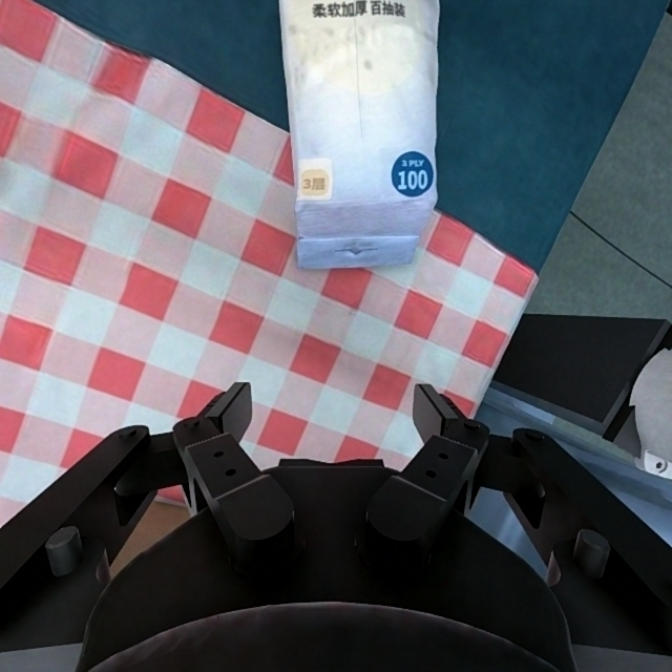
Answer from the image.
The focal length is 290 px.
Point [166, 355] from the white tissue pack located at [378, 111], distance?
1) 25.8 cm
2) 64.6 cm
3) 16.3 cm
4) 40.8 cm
1) 25.8 cm
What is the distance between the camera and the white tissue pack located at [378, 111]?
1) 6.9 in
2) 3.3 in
1) 6.9 in
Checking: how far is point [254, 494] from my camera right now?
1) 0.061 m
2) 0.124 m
1) 0.061 m
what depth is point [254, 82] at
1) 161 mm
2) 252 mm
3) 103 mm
2) 252 mm
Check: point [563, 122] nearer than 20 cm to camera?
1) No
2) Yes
1) No
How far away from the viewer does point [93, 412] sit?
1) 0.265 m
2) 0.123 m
1) 0.265 m
